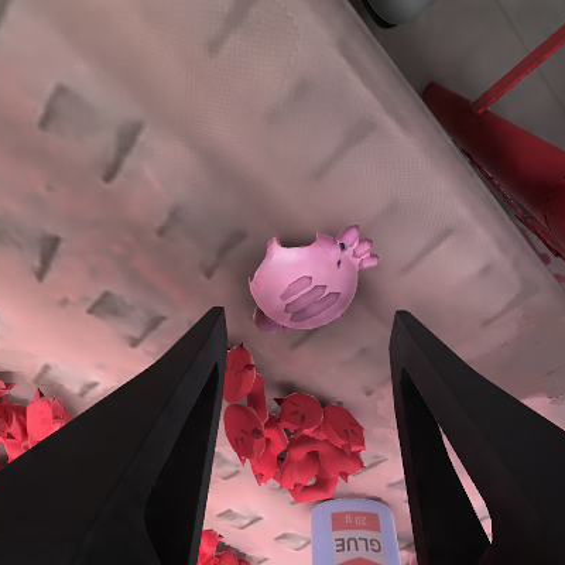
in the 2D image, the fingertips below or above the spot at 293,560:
above
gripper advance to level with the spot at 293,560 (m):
0.013
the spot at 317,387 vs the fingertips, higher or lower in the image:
lower
